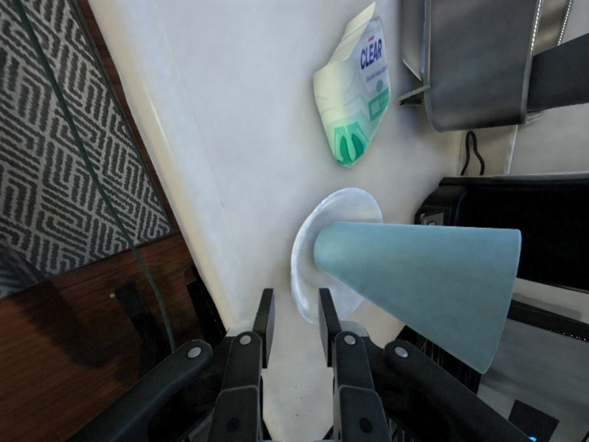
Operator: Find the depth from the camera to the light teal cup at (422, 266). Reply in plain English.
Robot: Relative to the camera, the light teal cup at (422, 266) sits at a depth of 113 mm.
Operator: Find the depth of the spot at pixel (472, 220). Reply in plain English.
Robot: Relative to the camera, the spot at pixel (472, 220) sits at a depth of 436 mm.
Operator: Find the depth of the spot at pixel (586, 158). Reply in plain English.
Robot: Relative to the camera, the spot at pixel (586, 158) sits at a depth of 358 mm.
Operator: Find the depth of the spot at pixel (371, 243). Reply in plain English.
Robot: Relative to the camera, the spot at pixel (371, 243) sits at a depth of 143 mm.
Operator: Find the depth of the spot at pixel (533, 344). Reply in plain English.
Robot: Relative to the camera, the spot at pixel (533, 344) sits at a depth of 400 mm.
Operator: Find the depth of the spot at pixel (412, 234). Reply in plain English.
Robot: Relative to the camera, the spot at pixel (412, 234) sits at a depth of 130 mm.
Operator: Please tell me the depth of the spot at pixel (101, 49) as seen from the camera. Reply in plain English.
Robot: From the viewpoint of this photo, the spot at pixel (101, 49) is 676 mm away.
